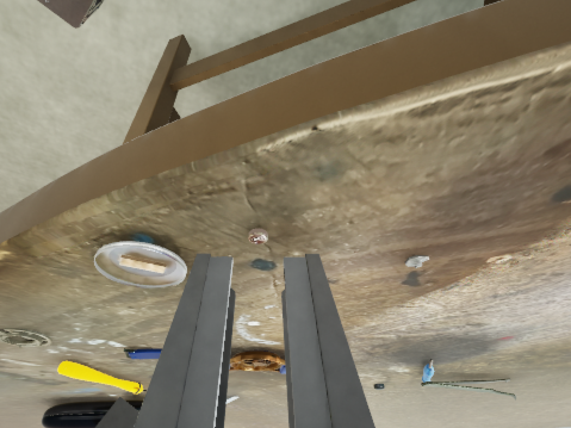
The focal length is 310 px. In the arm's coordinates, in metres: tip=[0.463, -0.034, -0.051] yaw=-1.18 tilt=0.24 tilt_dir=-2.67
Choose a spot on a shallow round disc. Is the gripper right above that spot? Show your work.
Shallow round disc: pixel (160, 261)
Where the gripper would land: (258, 244)
Gap right in the picture ~ -0.040 m
Gap up in the picture ~ -0.011 m
Picture right, in the arm's axes = (cos(yaw), sin(yaw)) = (cos(-1.18), sin(-1.18)) = (0.381, -0.925)
Picture up, in the arm's axes = (-sin(yaw), cos(yaw)) = (0.925, 0.381)
Move = gap right * picture right + gap up * picture up = -0.040 * (0.381, -0.925) + (-0.011) * (0.925, 0.381) = (-0.025, 0.033) m
Target = tip + move = (0.463, -0.034) + (-0.025, 0.033) = (0.438, -0.001) m
Distance to move = sqrt((-0.025)**2 + 0.033**2) = 0.041 m
Lined up (within 0.02 m)? 0.041 >= 0.02, so no
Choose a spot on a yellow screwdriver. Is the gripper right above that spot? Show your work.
Yellow screwdriver: pixel (100, 377)
Where the gripper would land: (258, 244)
Gap right in the picture ~ -0.137 m
Gap up in the picture ~ -0.200 m
Picture right, in the arm's axes = (cos(yaw), sin(yaw)) = (cos(-1.18), sin(-1.18)) = (0.381, -0.925)
Picture up, in the arm's axes = (-sin(yaw), cos(yaw)) = (0.925, 0.381)
Move = gap right * picture right + gap up * picture up = -0.137 * (0.381, -0.925) + (-0.200) * (0.925, 0.381) = (-0.237, 0.051) m
Target = tip + move = (0.463, -0.034) + (-0.237, 0.051) = (0.226, 0.017) m
Distance to move = sqrt((-0.237)**2 + 0.051**2) = 0.242 m
Lined up (within 0.02 m)? 0.242 >= 0.02, so no
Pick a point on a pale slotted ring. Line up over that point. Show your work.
Pale slotted ring: pixel (25, 343)
Where the gripper would land: (258, 244)
Gap right in the picture ~ -0.156 m
Gap up in the picture ~ -0.119 m
Picture right, in the arm's axes = (cos(yaw), sin(yaw)) = (cos(-1.18), sin(-1.18)) = (0.381, -0.925)
Picture up, in the arm's axes = (-sin(yaw), cos(yaw)) = (0.925, 0.381)
Move = gap right * picture right + gap up * picture up = -0.156 * (0.381, -0.925) + (-0.119) * (0.925, 0.381) = (-0.170, 0.099) m
Target = tip + move = (0.463, -0.034) + (-0.170, 0.099) = (0.293, 0.065) m
Distance to move = sqrt((-0.170)**2 + 0.099**2) = 0.197 m
Lined up already (within 0.02 m)? 0.197 >= 0.02, so no
